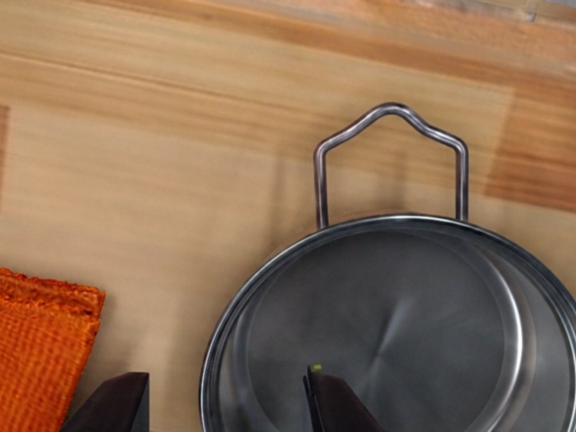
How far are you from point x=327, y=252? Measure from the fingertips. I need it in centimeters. 5 centimetres
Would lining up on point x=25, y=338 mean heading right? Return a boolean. false
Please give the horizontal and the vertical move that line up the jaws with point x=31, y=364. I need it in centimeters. 6 centimetres to the left / 1 centimetre up
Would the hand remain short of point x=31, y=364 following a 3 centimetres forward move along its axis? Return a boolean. false
